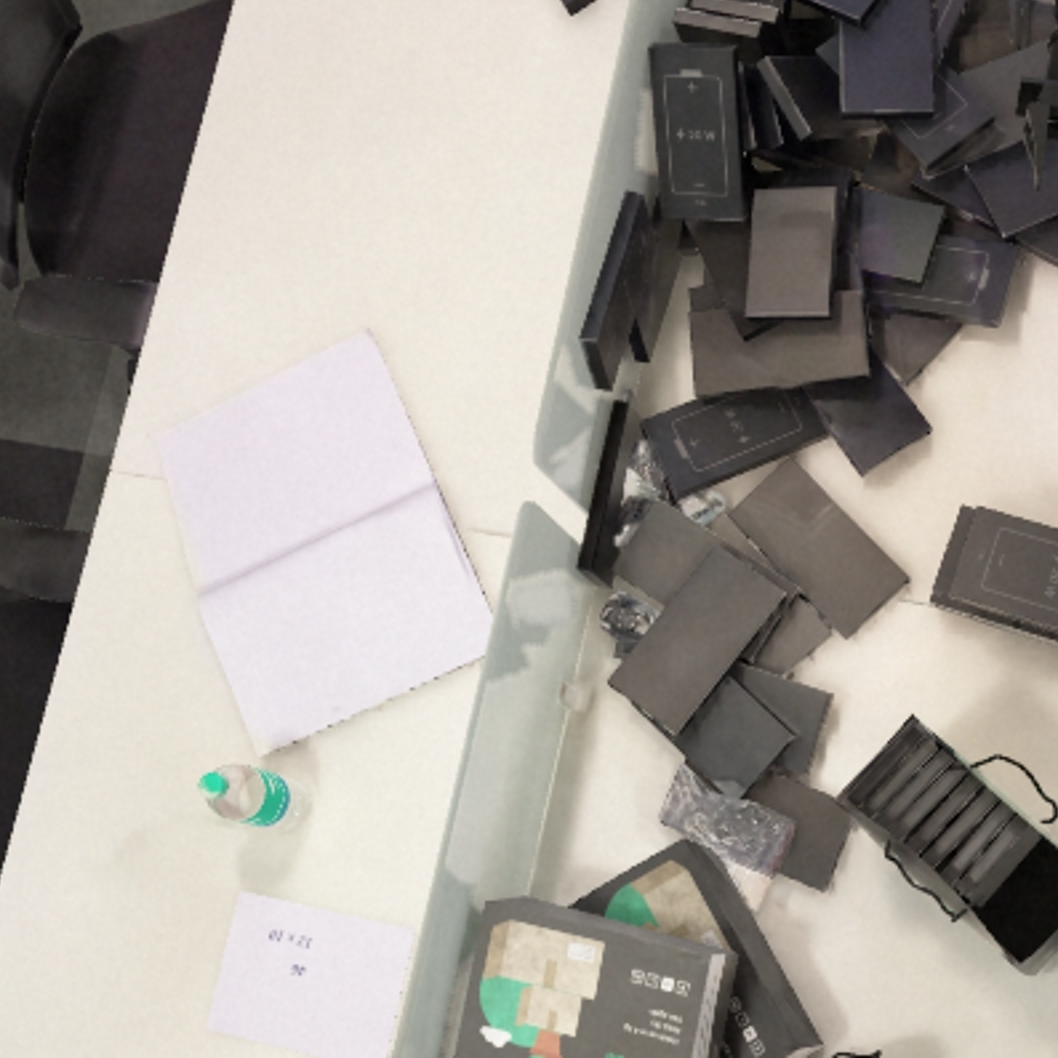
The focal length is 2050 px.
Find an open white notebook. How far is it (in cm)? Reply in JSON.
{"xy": [307, 459], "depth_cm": 237.3}
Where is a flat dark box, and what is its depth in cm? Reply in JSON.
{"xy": [1016, 552], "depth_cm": 201.9}
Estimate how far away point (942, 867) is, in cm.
195.2
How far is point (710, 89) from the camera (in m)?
2.127
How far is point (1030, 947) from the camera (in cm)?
205.9
